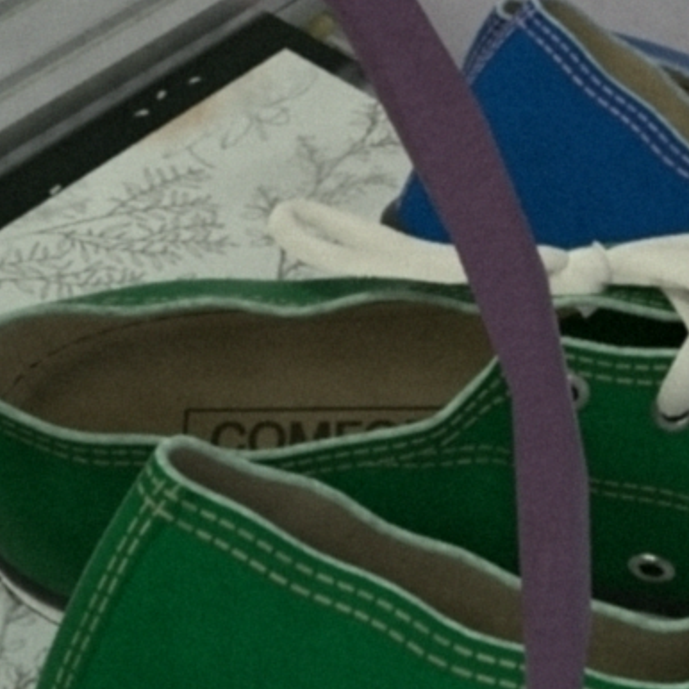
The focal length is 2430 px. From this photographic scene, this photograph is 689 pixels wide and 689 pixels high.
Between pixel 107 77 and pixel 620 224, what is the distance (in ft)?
0.958

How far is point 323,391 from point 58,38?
31.5cm

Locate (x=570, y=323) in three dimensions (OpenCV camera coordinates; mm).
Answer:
(39, -4, 417)

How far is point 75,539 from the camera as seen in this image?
41.2cm

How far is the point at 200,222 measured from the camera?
0.682 meters

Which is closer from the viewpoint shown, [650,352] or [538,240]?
[650,352]

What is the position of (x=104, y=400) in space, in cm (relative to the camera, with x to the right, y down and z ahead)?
(-4.5, 1.1, 46.0)

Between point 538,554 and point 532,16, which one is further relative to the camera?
point 532,16

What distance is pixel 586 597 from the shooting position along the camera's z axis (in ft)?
0.750

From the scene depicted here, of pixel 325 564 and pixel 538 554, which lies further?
pixel 325 564

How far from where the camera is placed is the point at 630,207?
478 millimetres

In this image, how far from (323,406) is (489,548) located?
54 millimetres

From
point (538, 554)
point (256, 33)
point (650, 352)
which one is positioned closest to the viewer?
point (538, 554)

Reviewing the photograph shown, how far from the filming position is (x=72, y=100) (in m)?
0.727

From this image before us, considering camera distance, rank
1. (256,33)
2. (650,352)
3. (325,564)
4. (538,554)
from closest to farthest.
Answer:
(538,554), (325,564), (650,352), (256,33)

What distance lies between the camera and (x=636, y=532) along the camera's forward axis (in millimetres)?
407

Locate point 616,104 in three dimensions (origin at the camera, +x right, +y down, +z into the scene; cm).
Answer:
(5.4, -4.8, 48.3)

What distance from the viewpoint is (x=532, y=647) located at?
22.9 centimetres

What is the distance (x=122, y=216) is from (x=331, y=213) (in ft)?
0.849

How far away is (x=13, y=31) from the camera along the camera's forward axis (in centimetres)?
74.4

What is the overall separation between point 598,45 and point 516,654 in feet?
0.675

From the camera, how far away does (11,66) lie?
73.1 centimetres

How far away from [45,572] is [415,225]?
0.116 m
